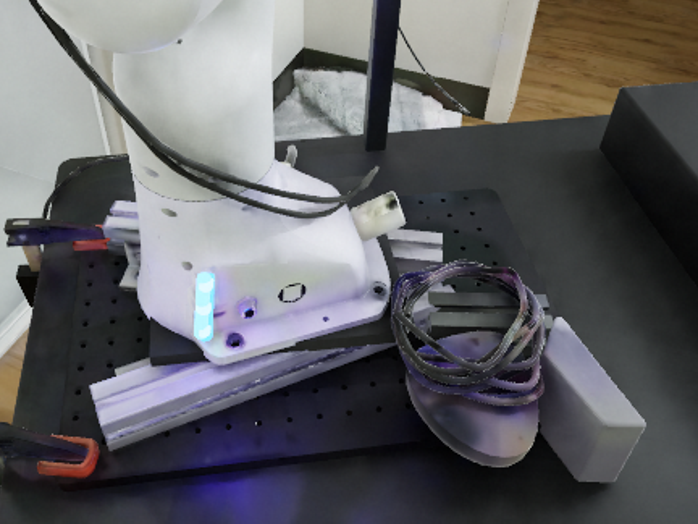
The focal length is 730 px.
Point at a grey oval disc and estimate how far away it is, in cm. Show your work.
Position in the image: (459, 427)
Opposite edges: (416, 410), (534, 438)
Size in pixels = √((534 - 416)² + (438 - 410)²) = 121 px
Actual size ≈ 8.9 cm
Depth = focal length × actual size / size in pixels = 730 × 8.9 / 121 = 53.7 cm
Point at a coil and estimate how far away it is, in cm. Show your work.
Position in the image: (412, 361)
Opposite edges: (392, 329), (545, 334)
Size in pixels = √((545 - 392)² + (334 - 329)²) = 153 px
Actual size ≈ 12.2 cm
Depth = focal length × actual size / size in pixels = 730 × 12.2 / 153 = 58.2 cm
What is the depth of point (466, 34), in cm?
211.7
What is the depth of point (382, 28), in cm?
78.0
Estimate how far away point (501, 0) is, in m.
2.011
